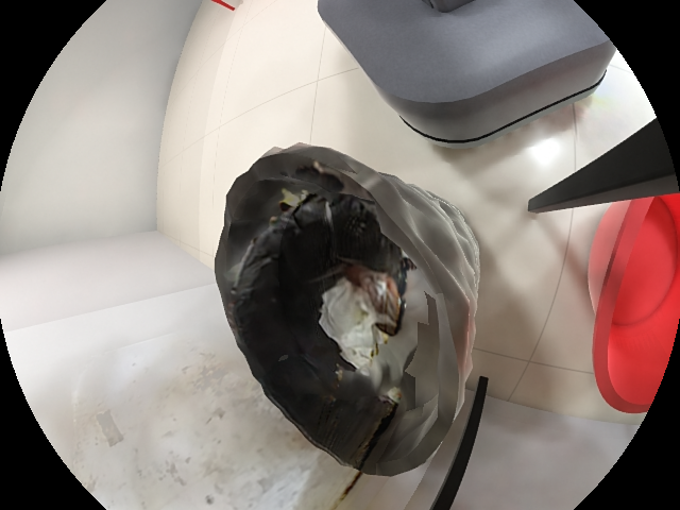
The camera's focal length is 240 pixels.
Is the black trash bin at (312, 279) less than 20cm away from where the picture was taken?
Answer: No.
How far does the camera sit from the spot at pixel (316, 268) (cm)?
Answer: 37.2cm.
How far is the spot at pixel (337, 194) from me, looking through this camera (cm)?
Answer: 29.4cm.
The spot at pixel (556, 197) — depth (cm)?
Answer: 20.0cm.
